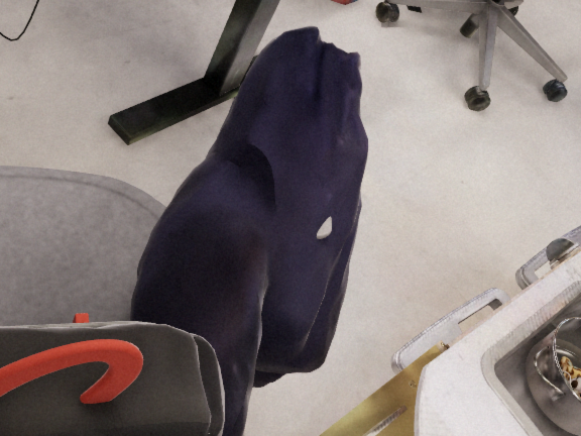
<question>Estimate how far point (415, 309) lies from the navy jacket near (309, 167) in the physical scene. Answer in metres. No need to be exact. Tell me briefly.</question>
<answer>Approximately 0.9 m.</answer>
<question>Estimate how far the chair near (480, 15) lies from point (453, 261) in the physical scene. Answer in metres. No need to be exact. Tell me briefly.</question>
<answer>Approximately 0.9 m.</answer>
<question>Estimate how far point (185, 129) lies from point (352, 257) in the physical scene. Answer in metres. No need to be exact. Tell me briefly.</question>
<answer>Approximately 0.5 m.</answer>
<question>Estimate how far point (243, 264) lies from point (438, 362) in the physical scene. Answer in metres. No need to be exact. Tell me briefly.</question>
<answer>Approximately 0.2 m.</answer>
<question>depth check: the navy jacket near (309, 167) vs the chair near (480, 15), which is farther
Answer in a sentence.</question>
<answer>The chair lies farther out.</answer>
